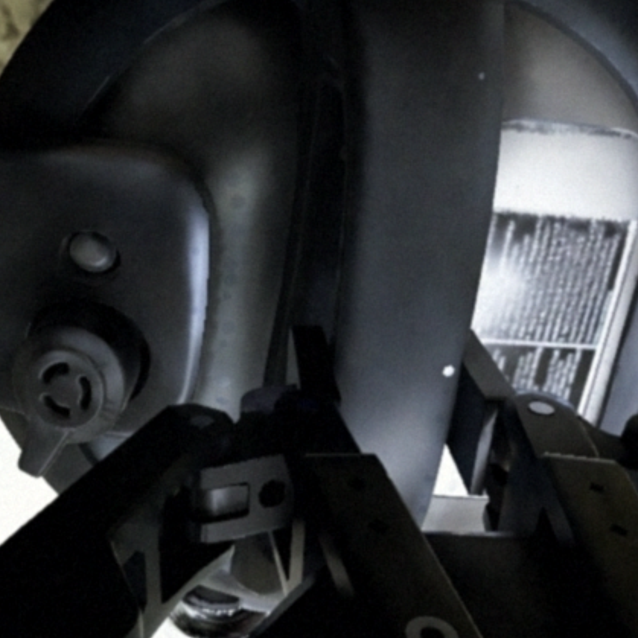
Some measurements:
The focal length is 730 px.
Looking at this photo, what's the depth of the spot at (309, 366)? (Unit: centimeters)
14.9 centimeters

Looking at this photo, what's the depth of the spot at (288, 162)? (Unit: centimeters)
18.7 centimeters

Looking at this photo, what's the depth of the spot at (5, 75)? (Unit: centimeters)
18.9 centimeters

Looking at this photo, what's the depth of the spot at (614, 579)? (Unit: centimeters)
8.5 centimeters

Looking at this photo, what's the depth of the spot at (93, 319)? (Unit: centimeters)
17.7 centimeters

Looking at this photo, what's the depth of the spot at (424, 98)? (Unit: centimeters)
15.1 centimeters

